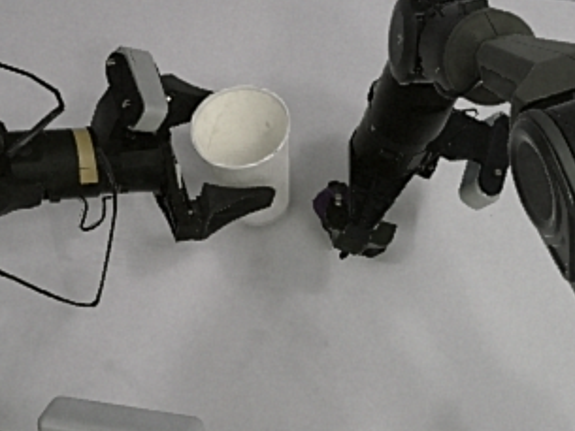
[INFO] estimated 3D distance, the point at [155, 362] to the point at [442, 426]: 25.3 cm.
[INFO] estimated depth of the point at [32, 113]: 107.9 cm.
[INFO] the point at [119, 89] camera depth: 83.1 cm.
[INFO] estimated depth of the point at [308, 356]: 89.9 cm.
[INFO] the point at [119, 89] → the point at [308, 356] length: 27.2 cm.
[INFO] the point at [219, 17] depth from viewpoint: 112.2 cm.
[INFO] real distance the point at [219, 17] to the point at [176, 215]: 34.1 cm.
[INFO] lens-to-point at [442, 426] distance: 85.0 cm.
